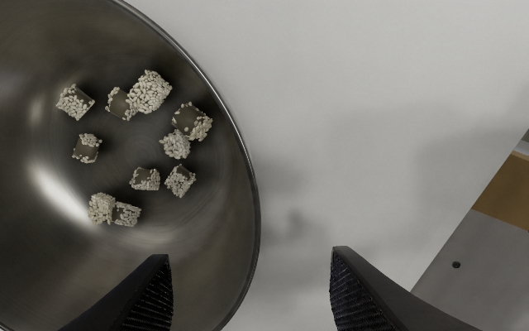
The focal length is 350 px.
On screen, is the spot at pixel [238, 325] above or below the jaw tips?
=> Below.
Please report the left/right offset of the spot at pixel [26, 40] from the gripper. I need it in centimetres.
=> Left by 13.0 centimetres.
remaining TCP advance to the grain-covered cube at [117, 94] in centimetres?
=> Approximately 14.1 centimetres.
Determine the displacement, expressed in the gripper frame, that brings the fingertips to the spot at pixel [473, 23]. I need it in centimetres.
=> Right by 13.1 centimetres / up by 8.4 centimetres / forward by 10.7 centimetres.
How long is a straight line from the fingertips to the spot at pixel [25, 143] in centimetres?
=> Approximately 22.3 centimetres.
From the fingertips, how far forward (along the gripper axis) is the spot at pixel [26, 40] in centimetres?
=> Approximately 12.7 centimetres.
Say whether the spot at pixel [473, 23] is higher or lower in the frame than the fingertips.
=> Higher.
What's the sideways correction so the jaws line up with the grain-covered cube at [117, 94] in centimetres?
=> Left by 8.6 centimetres.
